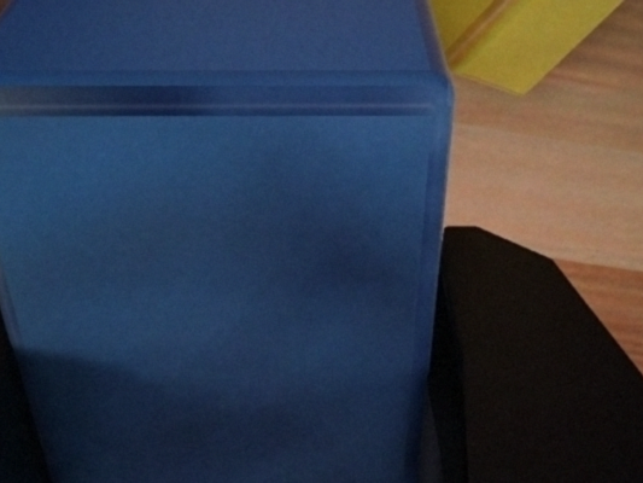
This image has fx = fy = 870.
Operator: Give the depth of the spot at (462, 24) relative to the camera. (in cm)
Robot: 11.2 centimeters from the camera.
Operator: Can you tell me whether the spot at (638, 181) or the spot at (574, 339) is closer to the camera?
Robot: Going with the spot at (574, 339).
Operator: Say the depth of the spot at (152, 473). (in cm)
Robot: The camera is 6.5 centimeters from the spot at (152, 473).
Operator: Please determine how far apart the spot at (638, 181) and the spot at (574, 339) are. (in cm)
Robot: Just about 13.1 centimeters.
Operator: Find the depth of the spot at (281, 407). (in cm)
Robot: 6.1 centimeters from the camera.
